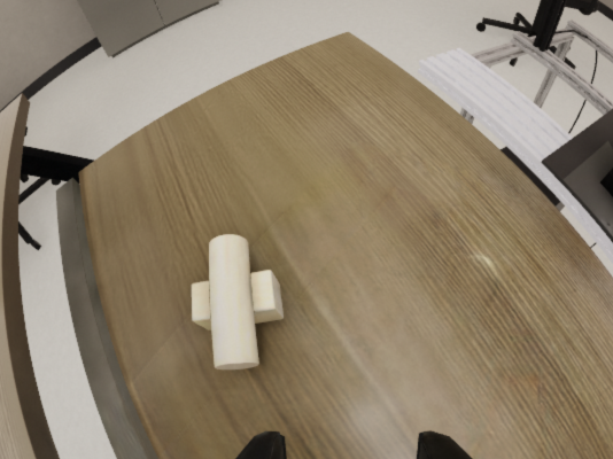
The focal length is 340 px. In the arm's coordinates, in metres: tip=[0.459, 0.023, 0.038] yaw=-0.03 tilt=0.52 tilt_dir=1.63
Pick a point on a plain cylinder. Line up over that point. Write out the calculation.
Plain cylinder: pixel (234, 329)
Going straight down, the gripper lands at: (353, 432)
Offset right in the image ~ -0.072 m
Offset up in the image ~ 0.064 m
Image right, in the arm's axes = (cos(yaw), sin(yaw)) = (cos(-0.03), sin(-0.03)) = (1.000, -0.030)
Image up, in the arm's axes = (-sin(yaw), cos(yaw)) = (0.030, 1.000)
Move = offset right * image right + offset up * image up = -0.072 * (1.000, -0.030) + 0.064 * (0.030, 1.000) = (-0.070, 0.066) m
New position = tip + move = (0.459, 0.023) + (-0.070, 0.066) = (0.389, 0.089) m
Length of the move = sqrt((-0.070)**2 + 0.066**2) = 0.096 m
Lined up before the move (within 0.02 m)? 0.096 >= 0.02, so no
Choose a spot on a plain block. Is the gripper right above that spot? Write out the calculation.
Plain block: pixel (269, 284)
Going straight down, the gripper lands at: (353, 432)
Offset right in the image ~ -0.055 m
Offset up in the image ~ 0.098 m
Image right, in the arm's axes = (cos(yaw), sin(yaw)) = (cos(-0.03), sin(-0.03)) = (1.000, -0.030)
Image up, in the arm's axes = (-sin(yaw), cos(yaw)) = (0.030, 1.000)
Move = offset right * image right + offset up * image up = -0.055 * (1.000, -0.030) + 0.098 * (0.030, 1.000) = (-0.052, 0.100) m
New position = tip + move = (0.459, 0.023) + (-0.052, 0.100) = (0.407, 0.123) m
Length of the move = sqrt((-0.052)**2 + 0.100**2) = 0.113 m
Lined up (within 0.02 m)? 0.113 >= 0.02, so no
